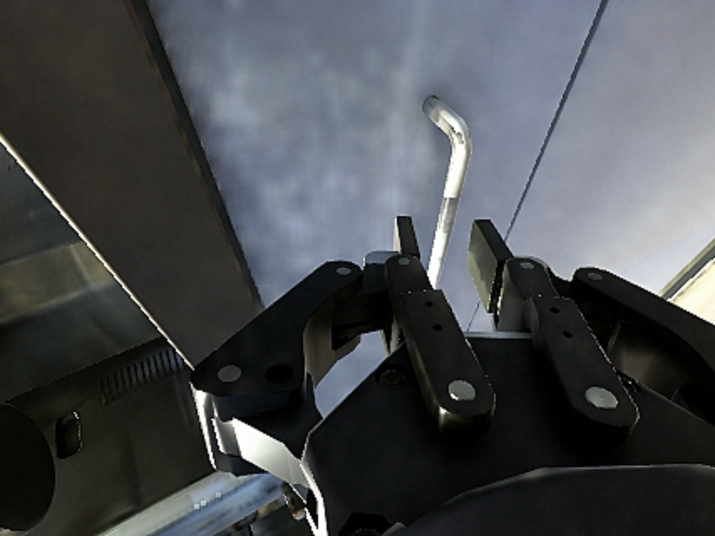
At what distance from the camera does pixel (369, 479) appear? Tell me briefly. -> From where the picture was taken, pixel (369, 479) is about 0.065 m away.
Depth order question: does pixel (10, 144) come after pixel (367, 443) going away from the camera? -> Yes
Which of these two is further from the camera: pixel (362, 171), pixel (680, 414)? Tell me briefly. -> Of pixel (362, 171) and pixel (680, 414), the more remote from the camera is pixel (362, 171).
